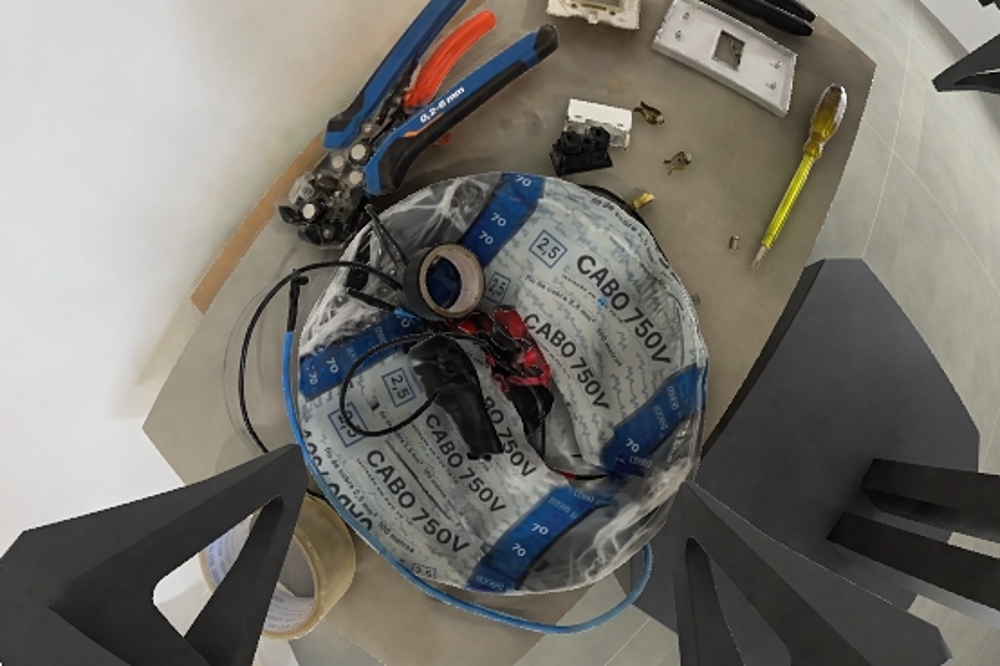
* **the white cover plate at <773, 64> up/down offset (gripper frame):** 17.3 cm up
* **measured fingertip distance to the blue-handled wire stripper at <378, 148>:** 22.6 cm
* **in-plane offset from the tool axis to the yellow screwdriver at <818, 138>:** 24.2 cm to the right, 10.9 cm up
* **offset from gripper axis to the black socket insert at <583, 150>:** 4.3 cm to the right, 7.5 cm up
* **offset to the spot at <224, 24>, gripper frame:** 15.5 cm to the left, 16.2 cm up, 13.2 cm forward
* **the spot at <623, 473> from gripper fingertips:** 14.8 cm
* **nearest to tool tip (the spot at <177, 293> vs the black electrical tape roll at <470, 298>):** the black electrical tape roll at <470, 298>
